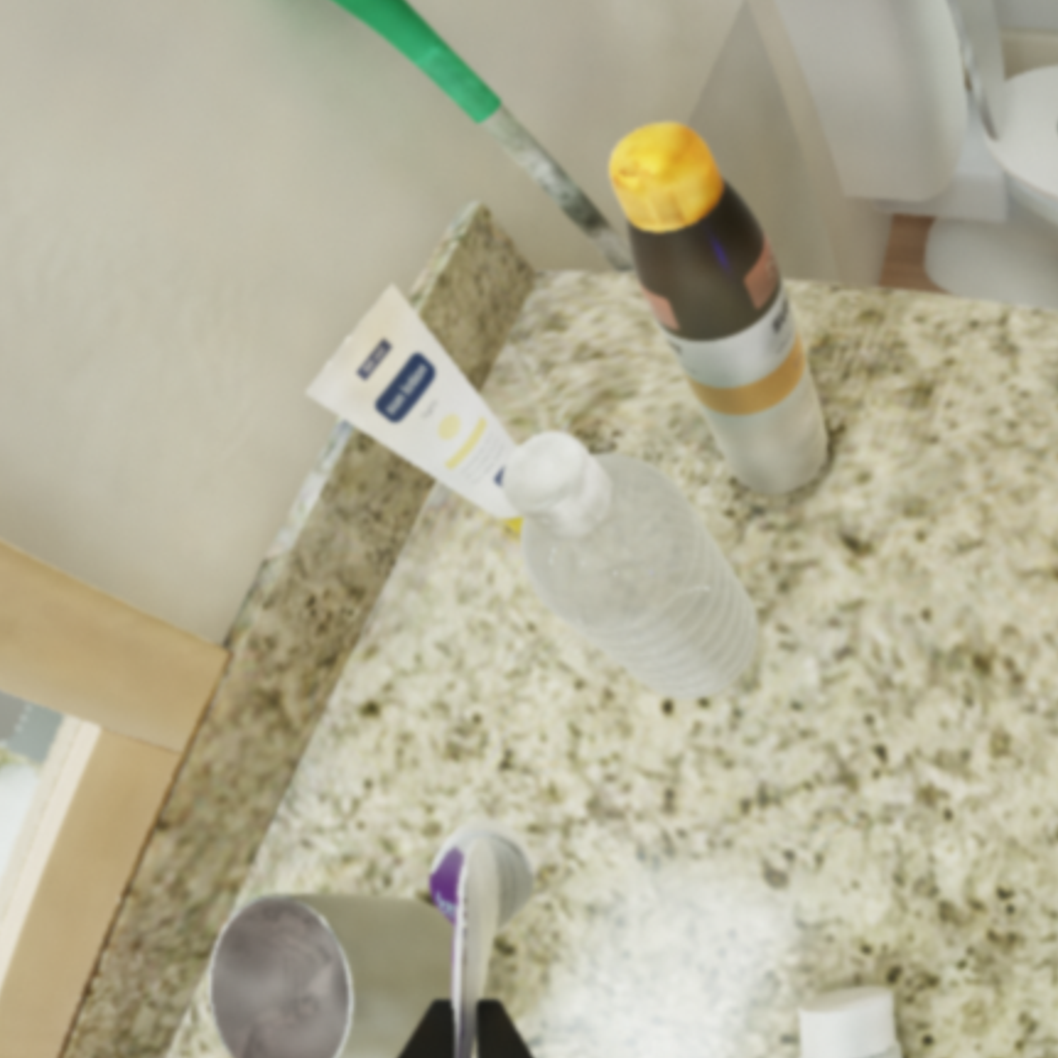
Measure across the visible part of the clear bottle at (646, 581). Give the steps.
Real size ≈ 5.7 cm
Endpoints: (588, 640), (704, 524)
Size in pixels = √((704 - 588)² + (640 - 524)²) = 164 px
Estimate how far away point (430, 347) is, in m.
0.330
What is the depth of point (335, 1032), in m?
0.309
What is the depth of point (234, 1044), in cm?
25.7
